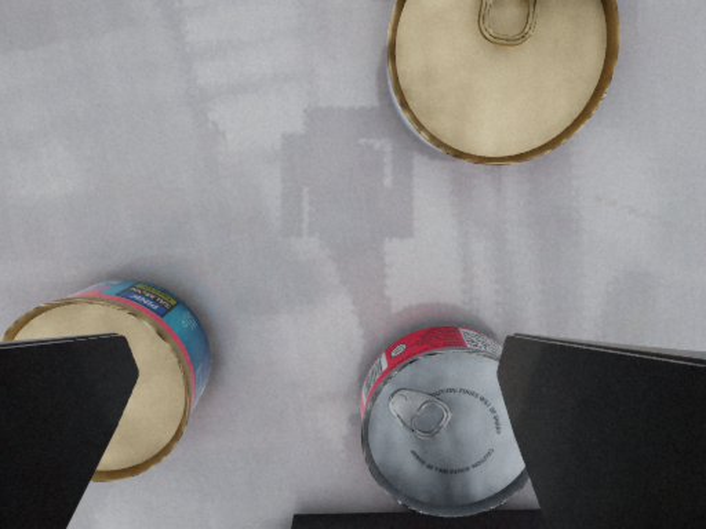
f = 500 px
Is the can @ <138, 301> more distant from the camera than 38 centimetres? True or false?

False

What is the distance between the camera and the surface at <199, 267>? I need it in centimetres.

The depth is 24.8 centimetres.

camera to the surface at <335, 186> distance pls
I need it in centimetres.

Approximately 23.9 centimetres.

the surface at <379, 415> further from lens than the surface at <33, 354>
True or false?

True

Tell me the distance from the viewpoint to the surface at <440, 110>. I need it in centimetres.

Approximately 19.1 centimetres.

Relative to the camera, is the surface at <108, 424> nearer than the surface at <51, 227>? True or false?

True

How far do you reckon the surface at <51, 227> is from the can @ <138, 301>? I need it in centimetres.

Estimated: 6.7 centimetres.

